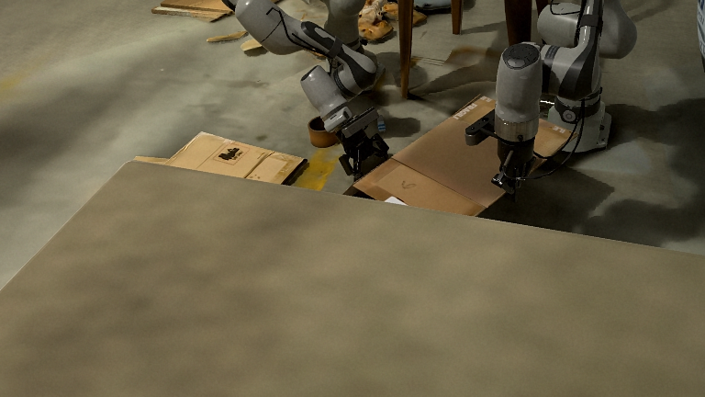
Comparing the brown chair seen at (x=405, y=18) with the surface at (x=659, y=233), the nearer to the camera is the surface at (x=659, y=233).
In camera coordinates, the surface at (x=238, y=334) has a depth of 2 ft.
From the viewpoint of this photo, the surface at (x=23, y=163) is 7 ft away.
